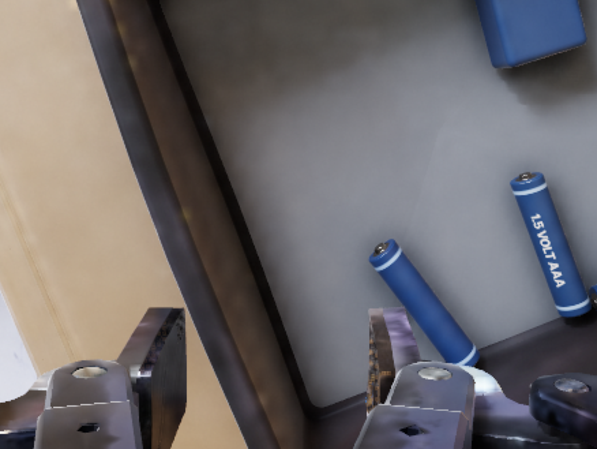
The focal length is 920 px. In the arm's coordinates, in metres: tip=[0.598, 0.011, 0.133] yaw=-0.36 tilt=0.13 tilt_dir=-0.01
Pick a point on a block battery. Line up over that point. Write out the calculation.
Block battery: pixel (525, 32)
Going straight down, the gripper lands at: (249, 260)
Gap right in the image: about 0.078 m
Gap up in the image: about 0.068 m
Image right, in the arm's axes = (cos(yaw), sin(yaw)) = (cos(-0.36), sin(-0.36)) = (0.936, -0.352)
Image up, in the arm's axes = (-sin(yaw), cos(yaw)) = (0.352, 0.936)
Move = gap right * image right + gap up * image up = 0.078 * (0.936, -0.352) + 0.068 * (0.352, 0.936) = (0.097, 0.036) m
Target = tip + move = (0.598, 0.011) + (0.097, 0.036) = (0.695, 0.047) m
Distance to move = sqrt(0.097^2 + 0.036^2) = 0.103 m
Lined up to begin with (within 0.02 m)? 0.103 >= 0.02, so no
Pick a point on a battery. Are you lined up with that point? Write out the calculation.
Battery: pixel (547, 234)
Going straight down, the gripper lands at: (249, 260)
Gap right in the image: about 0.089 m
Gap up in the image: about 0.008 m
Image right, in the arm's axes = (cos(yaw), sin(yaw)) = (cos(-0.36), sin(-0.36)) = (0.936, -0.352)
Image up, in the arm's axes = (-sin(yaw), cos(yaw)) = (0.352, 0.936)
Move = gap right * image right + gap up * image up = 0.089 * (0.936, -0.352) + 0.008 * (0.352, 0.936) = (0.086, -0.024) m
Target = tip + move = (0.598, 0.011) + (0.086, -0.024) = (0.684, -0.013) m
Distance to move = sqrt(0.086^2 + (-0.024)^2) = 0.089 m
Lined up (within 0.02 m)? 0.089 >= 0.02, so no
